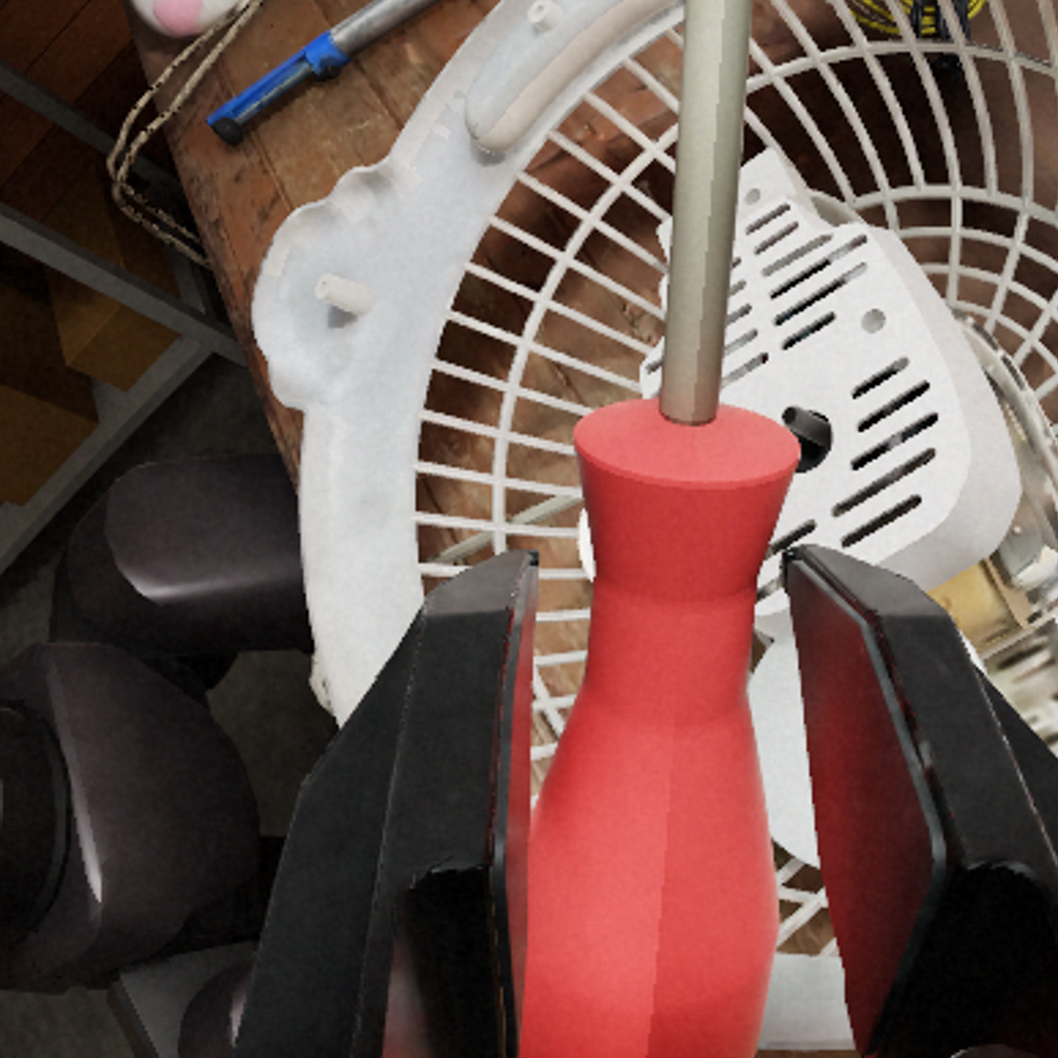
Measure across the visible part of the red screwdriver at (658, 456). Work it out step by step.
True span: about 1.8 cm
Edge pixels: (574, 449), (794, 469)
Span in the image = sqrt((794 - 574)^2 + (469 - 449)^2) = 221 px
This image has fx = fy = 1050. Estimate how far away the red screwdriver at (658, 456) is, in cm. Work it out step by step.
Distance from the camera = focal length * true span / span in the image = 1050 * 1.8 / 221 = 8.6 cm
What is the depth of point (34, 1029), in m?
1.42
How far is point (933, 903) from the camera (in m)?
0.06
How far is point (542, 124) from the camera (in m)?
0.26
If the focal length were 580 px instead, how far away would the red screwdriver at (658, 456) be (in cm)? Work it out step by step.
Distance from the camera = focal length * true span / span in the image = 580 * 1.8 / 221 = 4.7 cm
